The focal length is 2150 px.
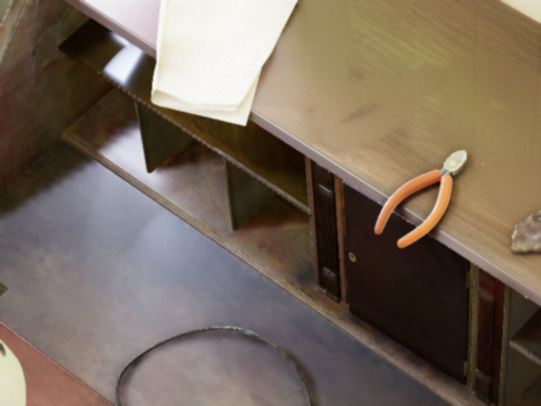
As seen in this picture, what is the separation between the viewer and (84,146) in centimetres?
241.4

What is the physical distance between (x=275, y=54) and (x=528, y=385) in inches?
16.63

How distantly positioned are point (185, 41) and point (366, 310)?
0.338m

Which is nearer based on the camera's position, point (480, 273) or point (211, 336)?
point (480, 273)

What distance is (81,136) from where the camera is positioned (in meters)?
2.421

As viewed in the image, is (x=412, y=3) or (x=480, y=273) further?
(x=412, y=3)

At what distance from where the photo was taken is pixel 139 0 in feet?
7.232

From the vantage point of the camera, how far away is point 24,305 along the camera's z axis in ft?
7.523

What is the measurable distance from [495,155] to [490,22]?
0.169 metres

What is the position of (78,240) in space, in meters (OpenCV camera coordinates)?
(-0.209, 0.041, 2.341)

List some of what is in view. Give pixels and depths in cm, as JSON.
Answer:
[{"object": "black cable", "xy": [292, 363], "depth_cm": 220.6}]

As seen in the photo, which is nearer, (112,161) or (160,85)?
(160,85)

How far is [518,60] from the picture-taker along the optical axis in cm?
212.6

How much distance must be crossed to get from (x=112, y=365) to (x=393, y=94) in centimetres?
41.7

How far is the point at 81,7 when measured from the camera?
2.209 metres

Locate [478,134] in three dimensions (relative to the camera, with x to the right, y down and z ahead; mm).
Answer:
(201, -66, 2074)

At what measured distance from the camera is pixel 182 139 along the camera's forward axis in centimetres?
240.0

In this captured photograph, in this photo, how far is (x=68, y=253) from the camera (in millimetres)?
2331
